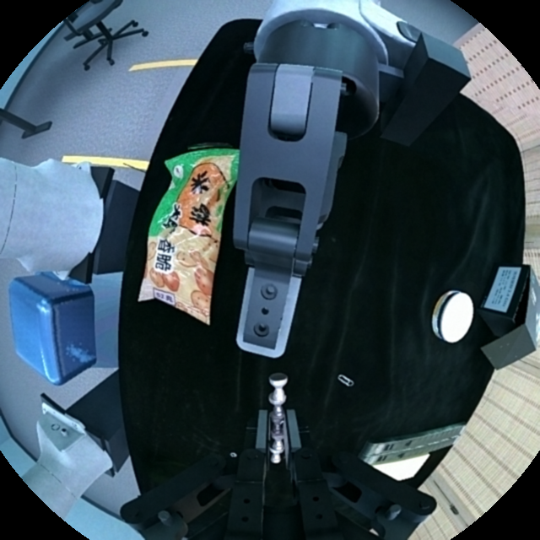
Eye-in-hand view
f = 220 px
Estimate how far from the lens the dark grey box at pixel (x=512, y=321) is. Report lengths in mm. Tell me briefly. Depth: 180 mm.
Can you estimate how far the surface at (x=284, y=311) is from the dark grey box at pixel (x=512, y=321) in mm? Tell me briefly. roughly 363 mm
Identify the one closer to the camera: the surface at (x=325, y=337) or the surface at (x=247, y=496). Answer in a sentence. That would be the surface at (x=247, y=496).
Can you tell if the surface at (x=288, y=375) is more than 430 mm away from the camera? No.
What's the additional depth of the surface at (x=159, y=228) compared with the surface at (x=284, y=311) in mm? Tell me briefly. Roughly 115 mm.
Need depth of the surface at (x=68, y=348) from the camera. Report lengths in mm. Tell me briefly. Estimated at 311 mm.
Where along the depth axis is the surface at (x=25, y=212), counting from the camera in mm? Tell me briefly. Roughly 123 mm.
